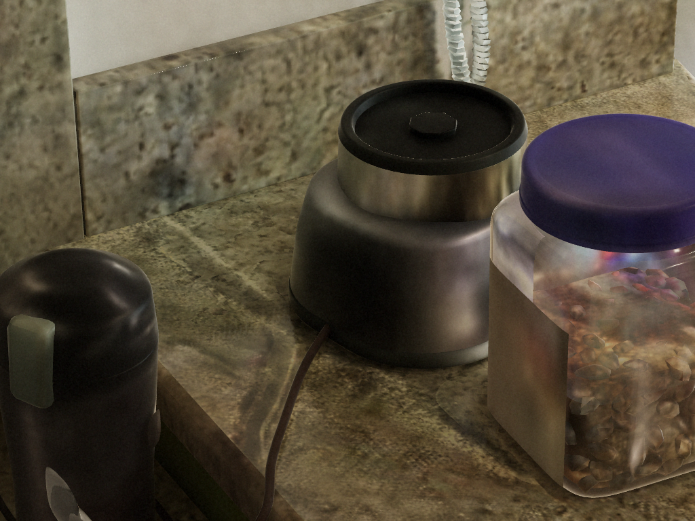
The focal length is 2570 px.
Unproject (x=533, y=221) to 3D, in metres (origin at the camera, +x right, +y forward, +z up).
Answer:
(0.098, 1.354, 0.021)

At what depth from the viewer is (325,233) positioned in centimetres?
152.1

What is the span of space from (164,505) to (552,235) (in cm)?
36.9

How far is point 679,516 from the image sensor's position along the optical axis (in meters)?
1.39

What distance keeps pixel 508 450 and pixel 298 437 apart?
0.388 feet

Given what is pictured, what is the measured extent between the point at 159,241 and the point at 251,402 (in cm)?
19.7

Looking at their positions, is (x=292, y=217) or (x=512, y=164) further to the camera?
(x=292, y=217)

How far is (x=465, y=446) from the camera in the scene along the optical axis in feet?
4.74

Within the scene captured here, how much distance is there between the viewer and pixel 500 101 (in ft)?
5.07

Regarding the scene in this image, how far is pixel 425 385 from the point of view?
1.50m

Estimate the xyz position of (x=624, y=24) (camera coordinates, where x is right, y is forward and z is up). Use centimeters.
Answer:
(19.3, 179.4, 16.5)

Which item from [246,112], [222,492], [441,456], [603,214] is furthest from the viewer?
[246,112]

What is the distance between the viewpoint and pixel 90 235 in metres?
1.65

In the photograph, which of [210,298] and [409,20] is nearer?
[210,298]

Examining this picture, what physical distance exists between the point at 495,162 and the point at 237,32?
24.8 cm

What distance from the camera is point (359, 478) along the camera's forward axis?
1419 millimetres

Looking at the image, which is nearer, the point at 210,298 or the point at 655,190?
the point at 655,190

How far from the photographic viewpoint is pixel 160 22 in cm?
162.6

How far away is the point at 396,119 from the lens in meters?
1.54

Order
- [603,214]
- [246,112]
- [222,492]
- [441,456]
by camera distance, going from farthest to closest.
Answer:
[246,112], [222,492], [441,456], [603,214]

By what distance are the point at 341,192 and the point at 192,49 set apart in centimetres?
17.7

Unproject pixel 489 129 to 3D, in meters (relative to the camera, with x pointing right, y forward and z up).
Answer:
(0.084, 1.525, 0.078)

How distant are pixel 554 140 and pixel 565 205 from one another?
0.219 feet
